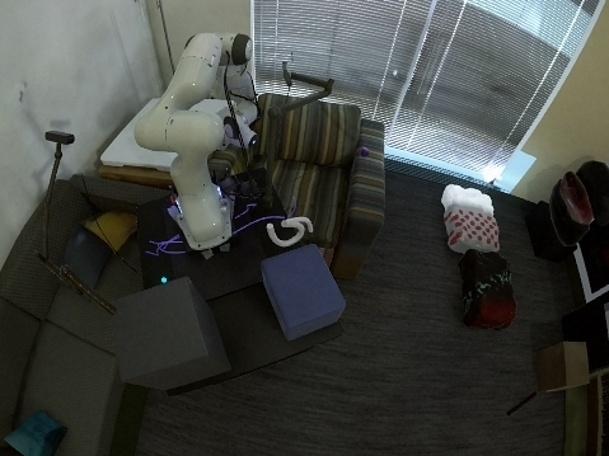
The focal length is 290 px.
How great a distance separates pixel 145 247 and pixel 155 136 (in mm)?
458

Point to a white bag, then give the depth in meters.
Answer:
(476, 212), 1.823 meters

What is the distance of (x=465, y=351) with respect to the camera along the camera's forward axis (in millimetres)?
1452

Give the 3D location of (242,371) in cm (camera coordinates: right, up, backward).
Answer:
(-17.6, -39.2, -70.9)

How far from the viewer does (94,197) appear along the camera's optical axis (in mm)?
1202

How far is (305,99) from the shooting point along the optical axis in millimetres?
895

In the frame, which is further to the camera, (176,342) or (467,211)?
(467,211)

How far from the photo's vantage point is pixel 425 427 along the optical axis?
1.20m

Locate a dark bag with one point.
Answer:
[481, 291]

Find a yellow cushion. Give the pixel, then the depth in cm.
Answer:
(121, 226), 115.7 cm

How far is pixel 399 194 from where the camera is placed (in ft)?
7.00

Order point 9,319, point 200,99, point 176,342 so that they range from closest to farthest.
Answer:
point 176,342 → point 200,99 → point 9,319

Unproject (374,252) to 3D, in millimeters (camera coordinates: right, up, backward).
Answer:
(454, -155, -1823)

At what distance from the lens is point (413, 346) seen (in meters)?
1.47

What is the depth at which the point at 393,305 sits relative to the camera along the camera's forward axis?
1616mm

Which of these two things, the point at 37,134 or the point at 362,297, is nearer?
the point at 37,134

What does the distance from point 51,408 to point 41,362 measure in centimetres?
22.7

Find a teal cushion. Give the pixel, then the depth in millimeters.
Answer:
[55, 436], 628 millimeters

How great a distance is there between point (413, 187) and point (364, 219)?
1227 millimetres

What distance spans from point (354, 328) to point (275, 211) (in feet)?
2.90

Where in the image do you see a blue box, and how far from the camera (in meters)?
(296, 285), 0.709 meters

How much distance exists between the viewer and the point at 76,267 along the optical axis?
104.2cm
